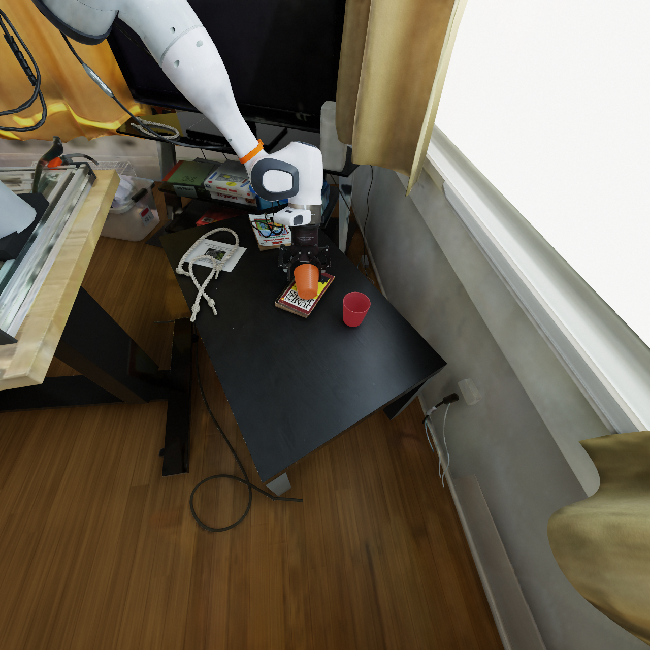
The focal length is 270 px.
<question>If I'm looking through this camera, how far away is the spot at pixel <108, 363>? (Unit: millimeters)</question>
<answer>Roughly 787 millimeters.</answer>
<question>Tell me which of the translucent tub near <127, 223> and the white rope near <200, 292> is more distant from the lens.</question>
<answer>The translucent tub.</answer>
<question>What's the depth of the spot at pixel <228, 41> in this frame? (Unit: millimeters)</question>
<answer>Roughly 1028 millimeters.</answer>
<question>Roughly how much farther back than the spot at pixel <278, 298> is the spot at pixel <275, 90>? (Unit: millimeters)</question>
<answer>Roughly 302 millimeters.</answer>
